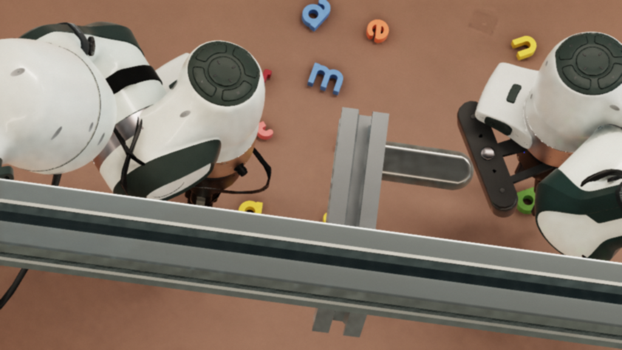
Tell me the distance from the camera to the orange round letter @ [380, 26].
8.9 ft

If I'm looking through this camera, how far away is the point at [547, 305]?
4.5 ft

distance from camera to the point at [325, 349]?
8.5 ft

